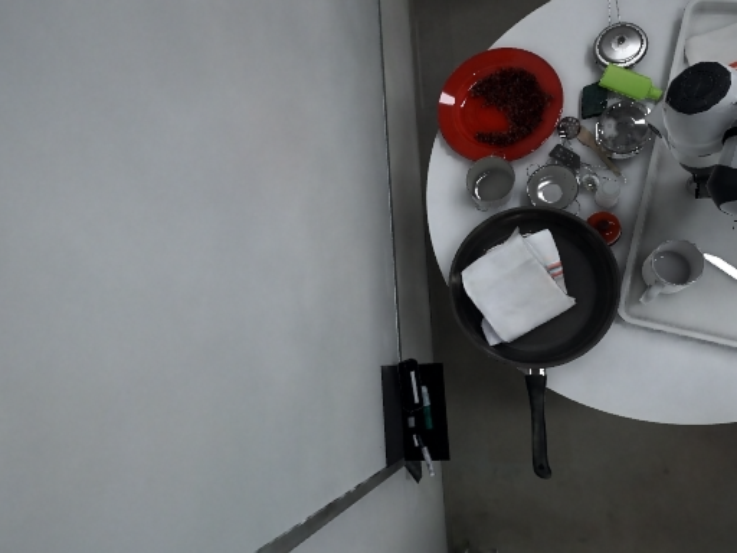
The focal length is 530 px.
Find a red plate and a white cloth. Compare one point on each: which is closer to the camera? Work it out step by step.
Red plate: pixel (458, 127), depth ~ 114.4 cm
White cloth: pixel (524, 303), depth ~ 99.4 cm
Compare the depths: 99.4 < 114.4
Answer: white cloth
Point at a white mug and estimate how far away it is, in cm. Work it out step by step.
Pixel: (681, 268)
Opposite edges: (643, 280), (702, 250)
Size in pixels = sqrt((702 - 643)**2 + (280 - 250)**2) = 66 px
Actual size ~ 11.5 cm
Distance from the camera = focal length * actual size / size in pixels = 530 * 11.5 / 66 = 92.3 cm
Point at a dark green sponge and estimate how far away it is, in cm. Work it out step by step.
Pixel: (599, 92)
Opposite edges: (594, 83), (594, 116)
Size in pixels = 116 - 83 = 33 px
Actual size ~ 7.0 cm
Distance from the camera = focal length * actual size / size in pixels = 530 * 7.0 / 33 = 112.4 cm
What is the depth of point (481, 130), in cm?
113.7
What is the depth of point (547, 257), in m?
0.98
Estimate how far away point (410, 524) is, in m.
1.25
